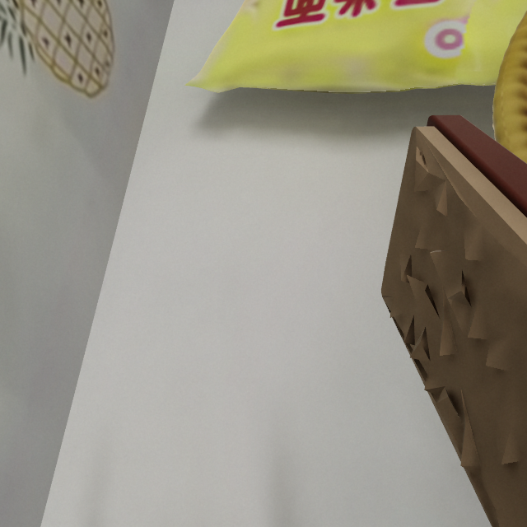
To grasp point (401, 53), the jaws have to slide right.
The approach depth from the fingertips to point (401, 53) is about 7 inches.
